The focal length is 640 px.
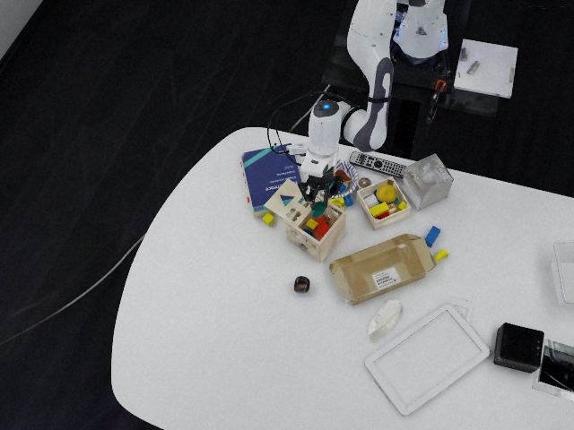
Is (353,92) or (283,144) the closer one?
(283,144)

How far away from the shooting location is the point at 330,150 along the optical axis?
1.760m

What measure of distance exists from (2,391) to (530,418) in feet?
6.878

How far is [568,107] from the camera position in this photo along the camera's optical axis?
3.187 meters

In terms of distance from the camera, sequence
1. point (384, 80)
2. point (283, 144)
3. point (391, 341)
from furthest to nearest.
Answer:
point (283, 144)
point (391, 341)
point (384, 80)

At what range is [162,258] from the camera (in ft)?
6.924

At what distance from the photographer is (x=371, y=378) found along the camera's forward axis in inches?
74.49

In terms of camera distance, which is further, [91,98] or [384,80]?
[91,98]

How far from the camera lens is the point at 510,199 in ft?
7.006

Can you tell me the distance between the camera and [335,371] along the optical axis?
6.259ft

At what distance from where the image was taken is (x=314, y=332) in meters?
1.965

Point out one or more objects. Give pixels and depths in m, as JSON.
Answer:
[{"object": "brown cardboard box", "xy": [402, 260], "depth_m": 2.000}, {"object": "white rectangular slab", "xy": [490, 58], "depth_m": 2.210}, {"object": "silver tissue box", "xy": [426, 192], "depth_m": 2.021}, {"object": "wooden shape sorter cube", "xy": [328, 243], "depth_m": 2.013}, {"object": "white plastic lid", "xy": [444, 337], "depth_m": 1.930}, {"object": "remote", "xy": [357, 160], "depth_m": 2.214}]

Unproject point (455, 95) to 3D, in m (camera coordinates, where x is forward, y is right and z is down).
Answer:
(2.164, 0.570, -0.406)

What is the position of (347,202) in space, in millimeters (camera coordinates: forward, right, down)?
(2136, 203, -41)

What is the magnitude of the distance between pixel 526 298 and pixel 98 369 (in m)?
1.760

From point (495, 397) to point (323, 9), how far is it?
2449mm

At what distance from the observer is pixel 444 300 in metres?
1.988

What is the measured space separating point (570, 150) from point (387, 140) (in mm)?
878
